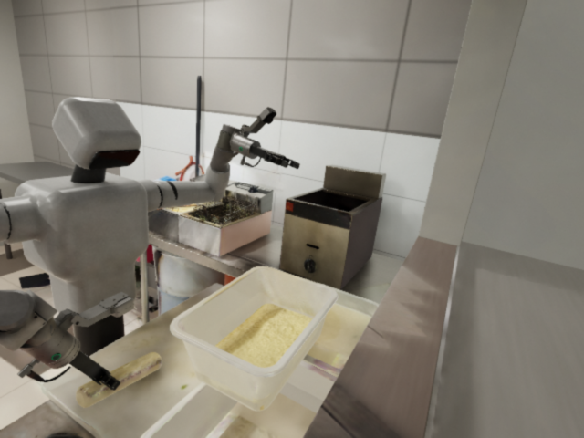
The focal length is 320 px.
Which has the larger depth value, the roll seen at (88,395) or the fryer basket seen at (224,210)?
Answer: The fryer basket.
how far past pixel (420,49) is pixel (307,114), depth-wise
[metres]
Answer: Approximately 0.33 metres.
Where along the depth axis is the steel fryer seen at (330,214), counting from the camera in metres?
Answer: Approximately 1.24 metres.
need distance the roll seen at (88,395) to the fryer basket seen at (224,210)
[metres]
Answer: Approximately 1.20 metres.
